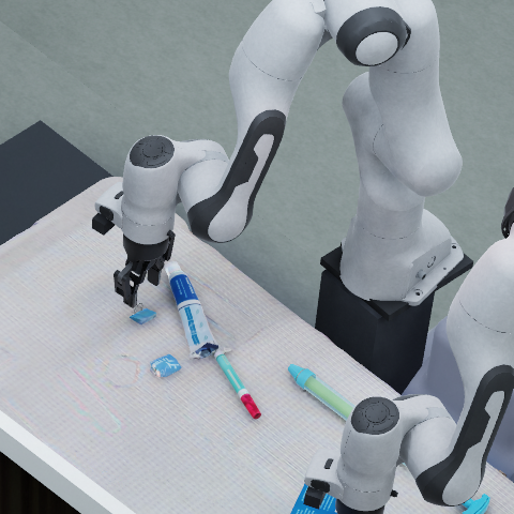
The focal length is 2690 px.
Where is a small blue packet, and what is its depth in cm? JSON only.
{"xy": [168, 367], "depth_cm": 445.4}
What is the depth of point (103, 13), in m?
6.132
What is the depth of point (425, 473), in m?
3.951
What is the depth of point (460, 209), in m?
5.754
